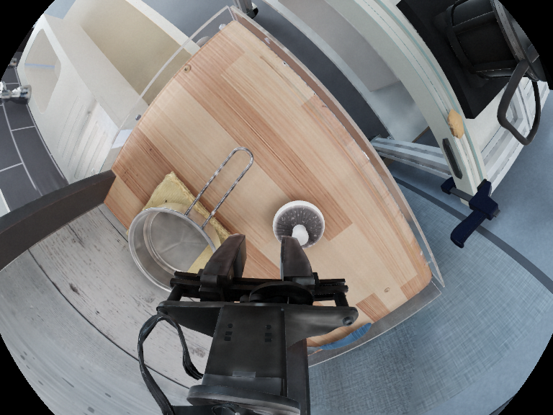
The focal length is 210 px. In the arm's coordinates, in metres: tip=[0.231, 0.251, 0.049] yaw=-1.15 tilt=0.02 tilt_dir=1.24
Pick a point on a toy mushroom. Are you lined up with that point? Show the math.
Toy mushroom: at (311, 230)
Where the gripper would land: (267, 217)
Offset right in the picture ~ 0.039 m
Offset up in the picture ~ -0.001 m
Picture right, in the arm's axes = (cos(yaw), sin(yaw)) = (cos(-1.15), sin(-1.15)) = (0.408, -0.913)
Picture up, in the arm's axes = (-sin(yaw), cos(yaw)) = (0.913, 0.408)
Move = offset right * picture right + offset up * picture up = 0.039 * (0.408, -0.913) + (-0.001) * (0.913, 0.408) = (0.015, -0.036) m
New position = tip + move = (0.231, 0.251) + (0.015, -0.036) = (0.246, 0.215) m
Length of the move = sqrt(0.015**2 + (-0.036)**2) = 0.039 m
Lined up (within 0.02 m)? 0.039 >= 0.02, so no
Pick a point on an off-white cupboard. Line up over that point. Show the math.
Off-white cupboard: at (163, 24)
Where the gripper would land: (267, 217)
Offset right in the picture ~ -0.153 m
Offset up in the picture ~ 0.255 m
Picture right, in the arm's axes = (cos(yaw), sin(yaw)) = (cos(-1.15), sin(-1.15)) = (0.408, -0.913)
Picture up, in the arm's axes = (-sin(yaw), cos(yaw)) = (0.913, 0.408)
Move = offset right * picture right + offset up * picture up = -0.153 * (0.408, -0.913) + 0.255 * (0.913, 0.408) = (0.170, 0.244) m
New position = tip + move = (0.231, 0.251) + (0.170, 0.244) = (0.401, 0.495) m
Length of the move = sqrt(0.170**2 + 0.244**2) = 0.297 m
Lined up already (within 0.02 m)? 0.297 >= 0.02, so no
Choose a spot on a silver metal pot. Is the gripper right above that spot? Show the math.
Silver metal pot: at (175, 248)
Where the gripper would land: (267, 217)
Offset right in the picture ~ -0.099 m
Offset up in the picture ~ -0.033 m
Picture right, in the arm's axes = (cos(yaw), sin(yaw)) = (cos(-1.15), sin(-1.15)) = (0.408, -0.913)
Picture up, in the arm's axes = (-sin(yaw), cos(yaw)) = (0.913, 0.408)
Move = offset right * picture right + offset up * picture up = -0.099 * (0.408, -0.913) + (-0.033) * (0.913, 0.408) = (-0.071, 0.077) m
New position = tip + move = (0.231, 0.251) + (-0.071, 0.077) = (0.160, 0.328) m
Length of the move = sqrt((-0.071)**2 + 0.077**2) = 0.105 m
Lined up (within 0.02 m)? 0.105 >= 0.02, so no
